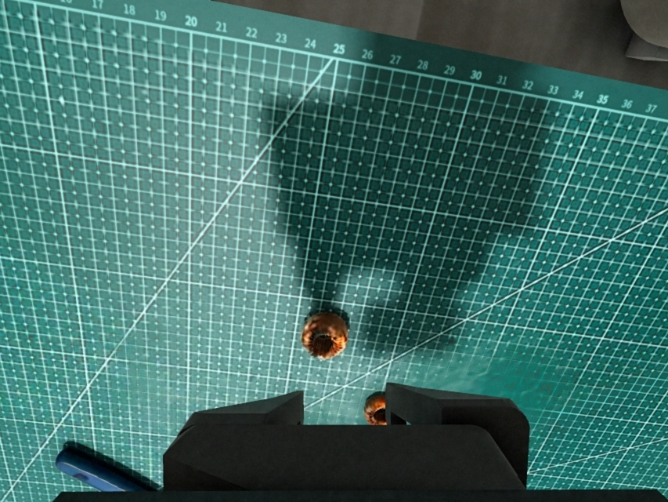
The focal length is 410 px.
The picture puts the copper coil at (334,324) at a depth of 19cm.
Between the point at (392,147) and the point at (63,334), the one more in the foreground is the point at (392,147).
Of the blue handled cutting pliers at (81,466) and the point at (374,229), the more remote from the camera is the blue handled cutting pliers at (81,466).
